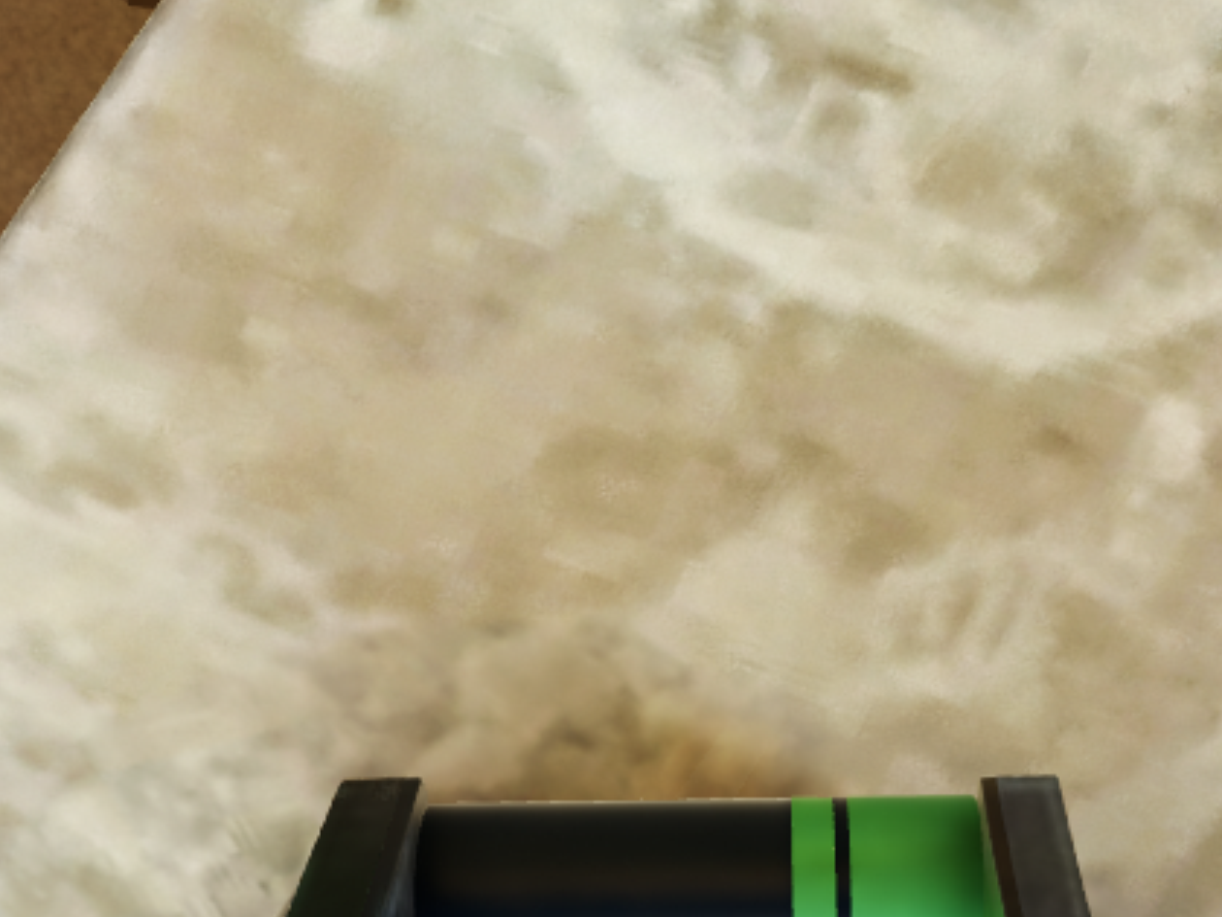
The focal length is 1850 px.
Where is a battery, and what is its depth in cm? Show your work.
Location: (627, 892)
Edges: (413, 888), (982, 880)
Size in the image = √((982 − 413)² + (888 − 880)²) = 569 px
Physical size ≈ 4.7 cm
Distance = focal length × physical size / size in the image = 1850 × 4.7 / 569 = 15.3 cm
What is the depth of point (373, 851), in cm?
14.6
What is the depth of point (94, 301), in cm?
22.8
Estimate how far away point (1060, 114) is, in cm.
22.0
